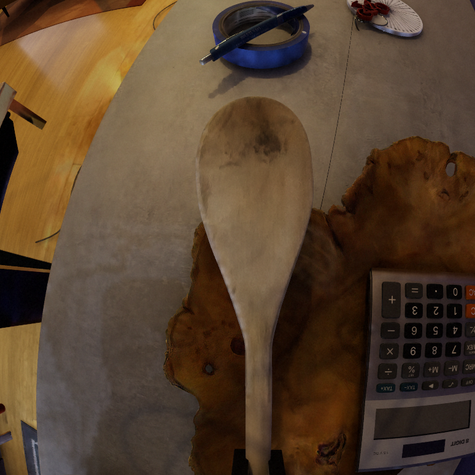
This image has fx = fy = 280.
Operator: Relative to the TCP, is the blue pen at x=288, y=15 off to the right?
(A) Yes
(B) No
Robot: (A) Yes
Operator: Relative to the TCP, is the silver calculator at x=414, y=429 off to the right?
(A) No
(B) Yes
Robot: (B) Yes
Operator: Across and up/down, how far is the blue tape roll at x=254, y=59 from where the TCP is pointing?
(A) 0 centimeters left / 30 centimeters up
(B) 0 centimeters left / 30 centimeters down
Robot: (A) 0 centimeters left / 30 centimeters up
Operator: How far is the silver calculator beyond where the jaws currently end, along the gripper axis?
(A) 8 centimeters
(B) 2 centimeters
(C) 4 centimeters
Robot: (C) 4 centimeters
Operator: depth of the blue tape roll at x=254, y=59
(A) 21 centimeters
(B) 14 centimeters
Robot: (A) 21 centimeters
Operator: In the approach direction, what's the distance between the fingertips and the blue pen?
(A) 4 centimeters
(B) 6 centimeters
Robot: (A) 4 centimeters
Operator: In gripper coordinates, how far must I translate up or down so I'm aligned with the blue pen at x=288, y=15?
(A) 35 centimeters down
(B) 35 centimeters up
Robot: (B) 35 centimeters up
